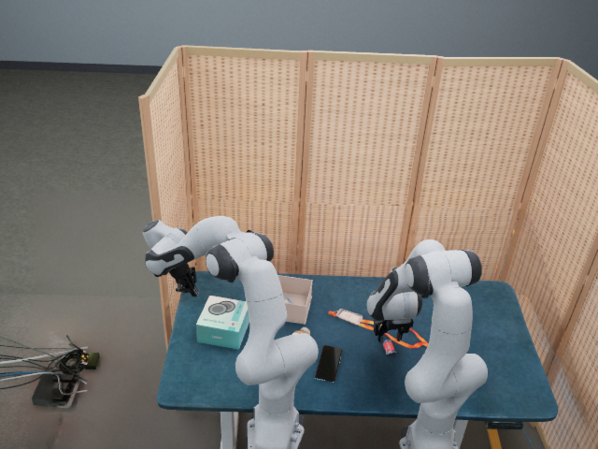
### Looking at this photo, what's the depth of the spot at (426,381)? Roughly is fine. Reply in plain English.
Its depth is about 183 cm.

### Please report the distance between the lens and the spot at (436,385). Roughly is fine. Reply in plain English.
That's 183 cm.

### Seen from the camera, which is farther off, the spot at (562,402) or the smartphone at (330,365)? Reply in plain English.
The more distant is the spot at (562,402).

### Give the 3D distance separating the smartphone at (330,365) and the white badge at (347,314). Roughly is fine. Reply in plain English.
I get 28 cm.

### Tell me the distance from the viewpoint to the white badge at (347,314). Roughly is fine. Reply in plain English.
Its depth is about 258 cm.

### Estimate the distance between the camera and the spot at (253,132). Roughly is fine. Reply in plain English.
The spot at (253,132) sits about 273 cm away.

